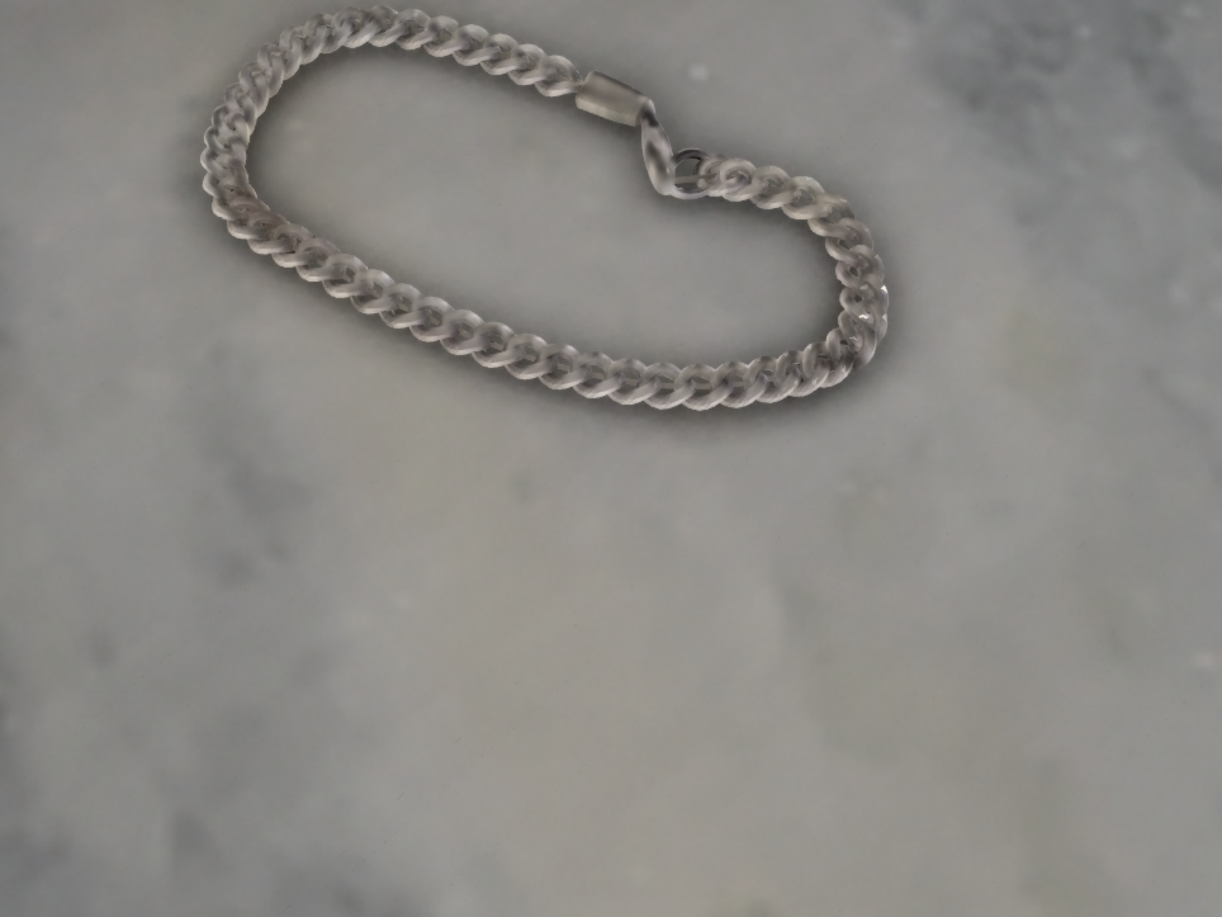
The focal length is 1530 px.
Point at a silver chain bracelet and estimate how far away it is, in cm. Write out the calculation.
Position in the image: (616, 98)
Endpoints: (225, 91), (874, 353)
Size in pixels = √((874 - 225)² + (353 - 91)²) = 700 px
True size ≈ 8.2 cm
Depth = focal length · true size / size in pixels = 1530 · 8.2 / 700 = 17.9 cm
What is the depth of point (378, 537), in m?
0.16
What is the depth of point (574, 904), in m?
0.15
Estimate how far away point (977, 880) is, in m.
0.15
